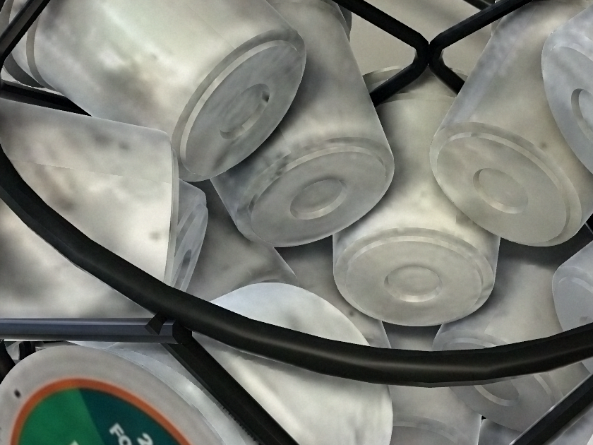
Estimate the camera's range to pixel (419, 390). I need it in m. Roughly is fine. 0.39 m
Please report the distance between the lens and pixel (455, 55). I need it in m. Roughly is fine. 0.67 m
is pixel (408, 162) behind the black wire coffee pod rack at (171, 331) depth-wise yep
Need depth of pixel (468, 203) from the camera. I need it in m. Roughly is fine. 0.35 m
